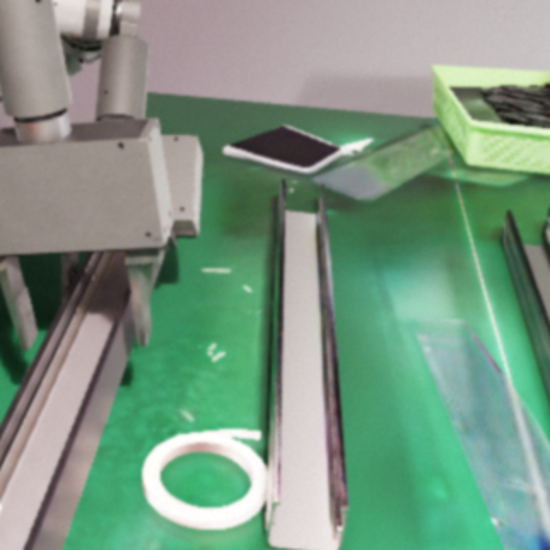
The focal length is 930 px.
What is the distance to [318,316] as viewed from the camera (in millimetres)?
1013

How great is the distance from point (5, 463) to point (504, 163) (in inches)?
40.55

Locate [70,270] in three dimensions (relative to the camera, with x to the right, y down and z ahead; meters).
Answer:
(-0.183, -0.004, 0.829)

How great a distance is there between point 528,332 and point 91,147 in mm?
591

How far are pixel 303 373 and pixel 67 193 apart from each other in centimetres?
35.7

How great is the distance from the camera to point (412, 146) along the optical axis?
1.512 meters

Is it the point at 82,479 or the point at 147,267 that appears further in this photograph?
the point at 147,267

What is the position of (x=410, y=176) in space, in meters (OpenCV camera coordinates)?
(0.203, -0.148, 1.397)

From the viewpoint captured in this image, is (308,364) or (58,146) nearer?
(58,146)

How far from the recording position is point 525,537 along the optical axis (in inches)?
30.08

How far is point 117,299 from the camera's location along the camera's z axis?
2.896 ft

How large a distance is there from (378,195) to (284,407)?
53.0 cm

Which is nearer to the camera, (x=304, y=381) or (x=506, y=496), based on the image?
(x=506, y=496)

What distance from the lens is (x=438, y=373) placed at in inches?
37.46

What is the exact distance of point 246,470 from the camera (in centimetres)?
78.7

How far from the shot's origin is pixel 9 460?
26.01 inches

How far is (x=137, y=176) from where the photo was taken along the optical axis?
635 mm

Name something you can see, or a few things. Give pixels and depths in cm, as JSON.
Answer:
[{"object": "green plastic basket", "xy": [520, 149], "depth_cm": 145.1}, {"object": "white tape roll", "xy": [205, 521], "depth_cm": 72.1}]
